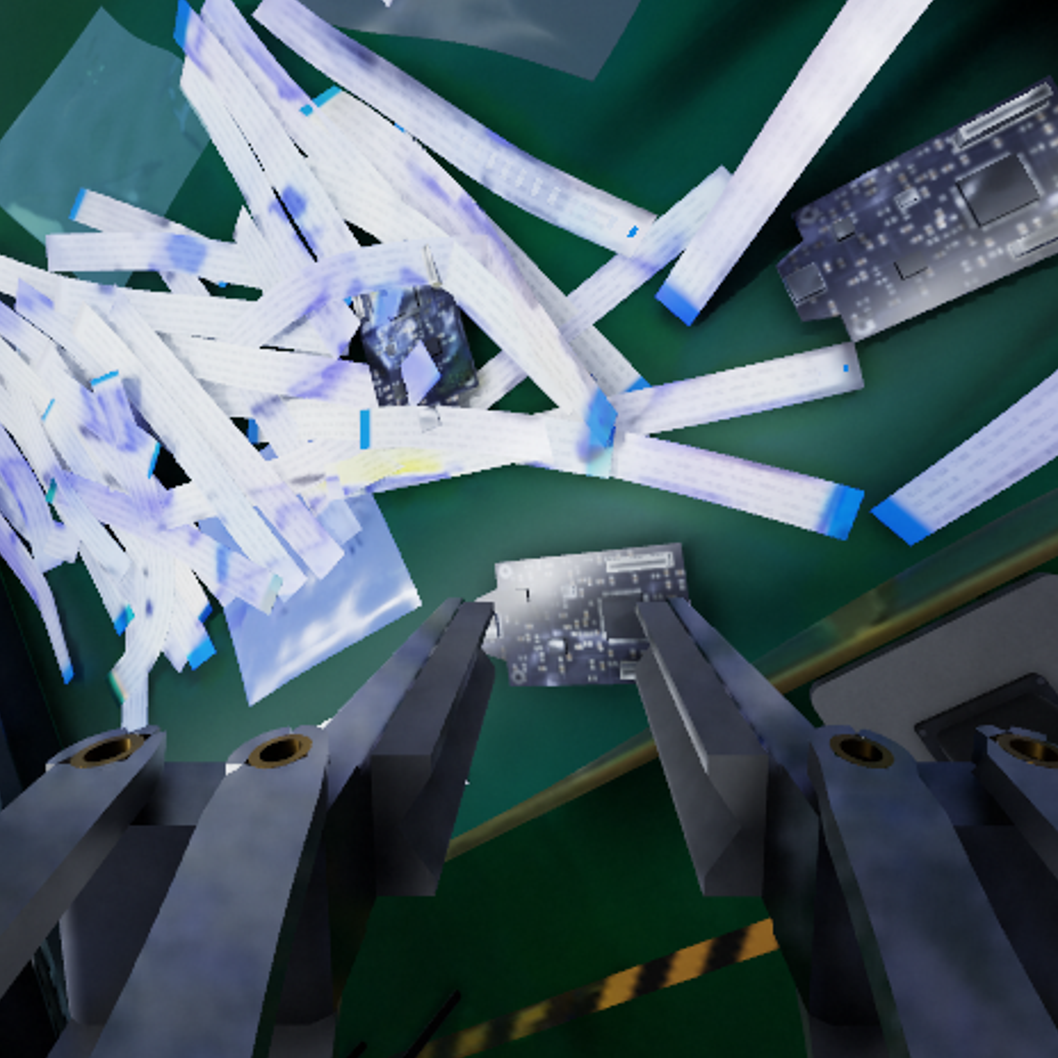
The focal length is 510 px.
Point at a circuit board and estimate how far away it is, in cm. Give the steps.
Position in the image: (1011, 190)
Edge pixels: (905, 153), (978, 288)
Size in the image = √((978 - 905)² + (288 - 153)²) = 153 px
Real size ≈ 4.1 cm
Depth = focal length × real size / size in the image = 510 × 4.1 / 153 = 13.7 cm
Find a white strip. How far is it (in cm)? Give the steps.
Position in the image: (767, 489)
Edge pixels: (613, 449), (854, 515)
Size in the image = √((854 - 613)² + (515 - 449)²) = 250 px
Real size ≈ 7.2 cm
Depth = focal length × real size / size in the image = 510 × 7.2 / 250 = 14.7 cm
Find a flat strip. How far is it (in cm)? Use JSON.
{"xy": [714, 402], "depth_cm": 15.6}
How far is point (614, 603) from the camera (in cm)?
15.6
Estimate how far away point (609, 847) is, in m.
1.028
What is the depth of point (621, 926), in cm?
101.8
